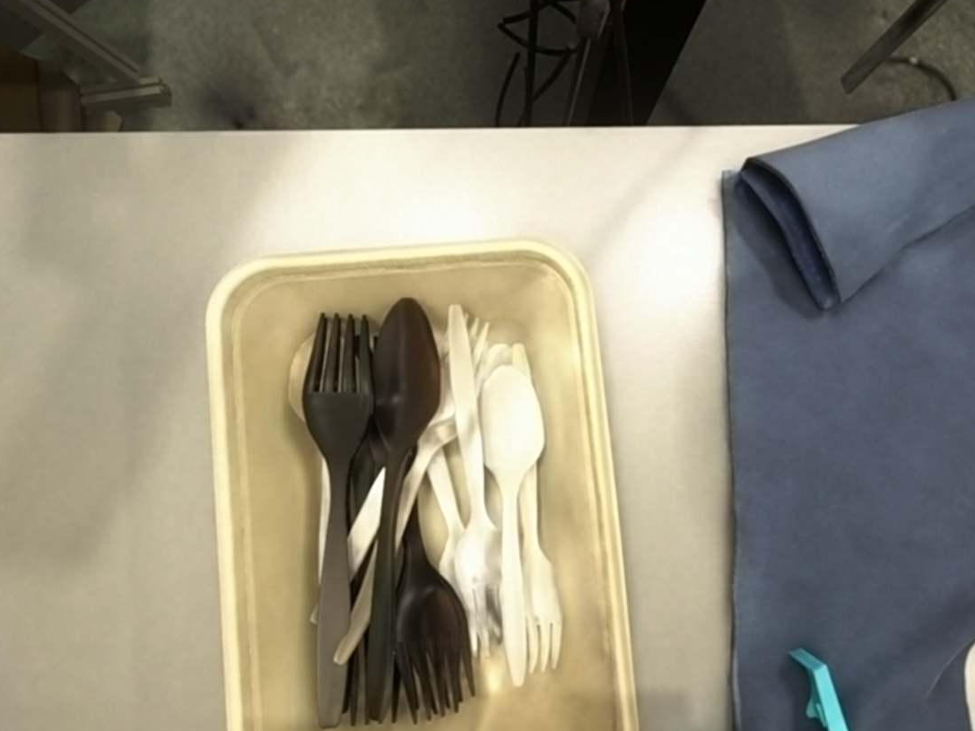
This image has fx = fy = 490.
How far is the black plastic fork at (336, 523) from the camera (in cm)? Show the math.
Actual span ≈ 17.6 cm
Opposite edges: (336, 313), (336, 727)
Apparent span = 727 - 313 = 414 px
Depth = focal length * actual span / apparent span = 490 * 17.6 / 414 = 20.8 cm
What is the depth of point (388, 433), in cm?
21.9
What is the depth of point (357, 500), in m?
0.227
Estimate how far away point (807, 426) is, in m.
0.244
